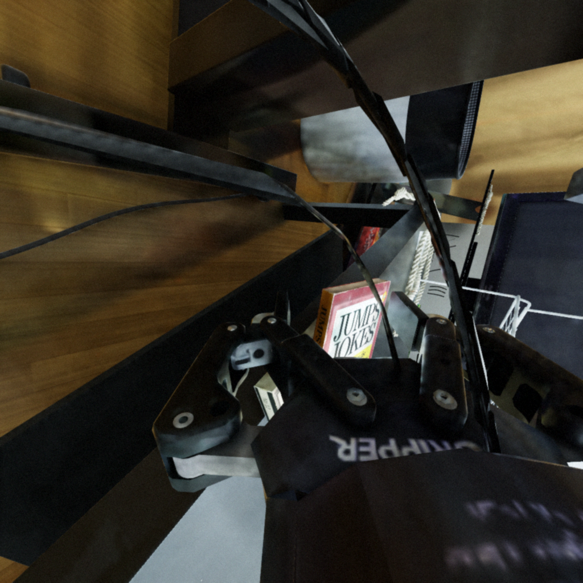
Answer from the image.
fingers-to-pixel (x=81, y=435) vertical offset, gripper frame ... down by 20.2 cm
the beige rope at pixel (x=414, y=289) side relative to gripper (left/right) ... right
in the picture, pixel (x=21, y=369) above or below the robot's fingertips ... below
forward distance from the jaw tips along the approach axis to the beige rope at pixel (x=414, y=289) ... 30.1 cm
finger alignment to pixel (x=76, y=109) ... left by 32.5 cm, up by 16.9 cm
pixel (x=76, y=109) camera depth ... 32.1 cm
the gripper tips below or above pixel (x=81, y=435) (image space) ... above
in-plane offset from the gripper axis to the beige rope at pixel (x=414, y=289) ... right by 21.8 cm, down by 11.9 cm
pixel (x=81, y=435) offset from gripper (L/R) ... left by 28.7 cm
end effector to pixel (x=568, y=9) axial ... 11.7 cm
